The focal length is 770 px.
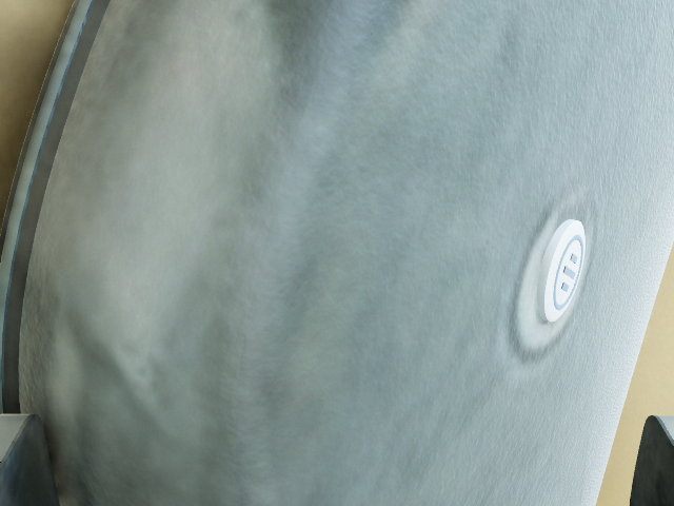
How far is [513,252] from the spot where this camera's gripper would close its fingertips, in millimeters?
41

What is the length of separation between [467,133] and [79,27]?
61mm

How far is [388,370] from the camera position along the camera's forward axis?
113 millimetres

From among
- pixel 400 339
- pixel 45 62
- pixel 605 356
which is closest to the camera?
pixel 400 339

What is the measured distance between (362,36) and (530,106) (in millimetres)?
46

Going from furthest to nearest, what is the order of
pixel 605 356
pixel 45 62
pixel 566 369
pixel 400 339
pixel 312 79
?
pixel 605 356
pixel 566 369
pixel 45 62
pixel 400 339
pixel 312 79

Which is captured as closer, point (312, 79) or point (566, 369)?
point (312, 79)

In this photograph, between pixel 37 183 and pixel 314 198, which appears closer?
pixel 314 198

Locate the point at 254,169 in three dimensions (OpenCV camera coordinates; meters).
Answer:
(-0.010, -0.010, 0.091)

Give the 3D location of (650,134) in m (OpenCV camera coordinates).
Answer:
(0.075, -0.029, 0.185)

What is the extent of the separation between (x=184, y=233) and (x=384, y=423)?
0.04 meters

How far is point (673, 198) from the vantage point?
8.85 inches

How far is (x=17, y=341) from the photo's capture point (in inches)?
4.67

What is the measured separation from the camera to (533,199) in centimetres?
13.7

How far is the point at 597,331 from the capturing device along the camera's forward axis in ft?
0.61

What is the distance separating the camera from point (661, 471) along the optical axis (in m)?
0.10

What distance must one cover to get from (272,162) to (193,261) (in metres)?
0.02

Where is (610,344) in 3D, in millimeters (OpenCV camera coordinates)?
(71, 24, 200)

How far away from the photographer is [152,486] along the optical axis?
4.07 inches

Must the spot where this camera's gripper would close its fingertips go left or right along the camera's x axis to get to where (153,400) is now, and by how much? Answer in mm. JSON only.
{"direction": "left", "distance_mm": 25}

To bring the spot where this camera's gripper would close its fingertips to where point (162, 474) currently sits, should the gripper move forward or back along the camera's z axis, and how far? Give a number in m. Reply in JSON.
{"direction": "back", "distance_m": 0.024}

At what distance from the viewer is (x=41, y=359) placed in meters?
0.11

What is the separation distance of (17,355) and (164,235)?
0.04 metres

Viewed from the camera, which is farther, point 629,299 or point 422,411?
point 629,299

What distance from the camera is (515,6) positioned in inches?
4.67

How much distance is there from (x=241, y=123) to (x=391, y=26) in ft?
0.07

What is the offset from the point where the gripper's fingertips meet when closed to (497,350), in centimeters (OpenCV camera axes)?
(2.8, -0.8, 1.4)
